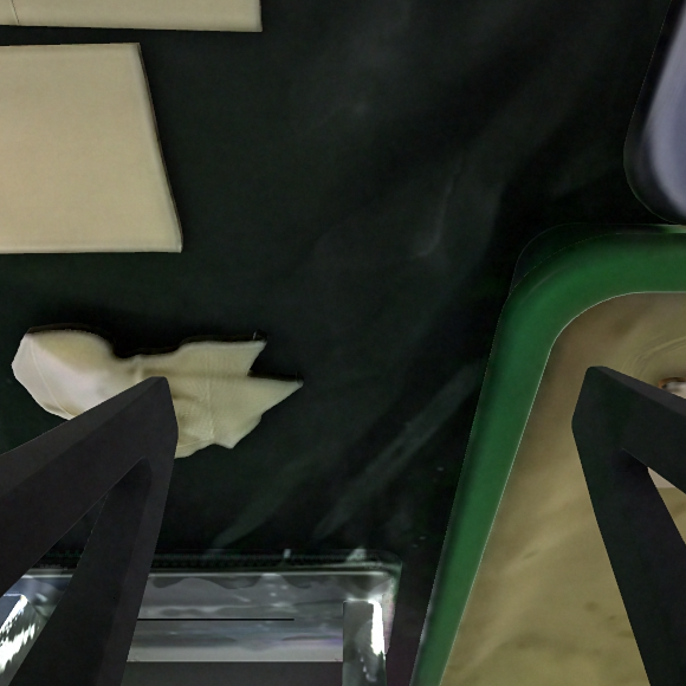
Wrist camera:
**What's the distance from my viewpoint to the cream dough square at column 69, row 115 (cm)? A rough figure will do.**
13

**how far away is the point at column 317, row 587 from the camera in this shot
Measure in cm. A rough figure will do.**
25

**What's the distance to the silver pasta machine at column 282, row 583 from the camera position (cm)? A rough figure will do.**
25

**how far is it the silver pasta machine at column 282, row 583 to the cream dough square at column 69, row 115
Measure in cm. A rough figure will do.**
21

**Need the closer of the point at column 616, row 383 and the point at column 597, row 356 to the camera.**
point at column 616, row 383

**Less than 10cm between the lens and the point at column 679, row 340?**
No.

**Looking at this photo, is the point at column 561, row 416 farther from the camera than the point at column 675, row 201?**
Yes.

**depth of the point at column 239, row 27
Measure in cm. A rough figure will do.**
12

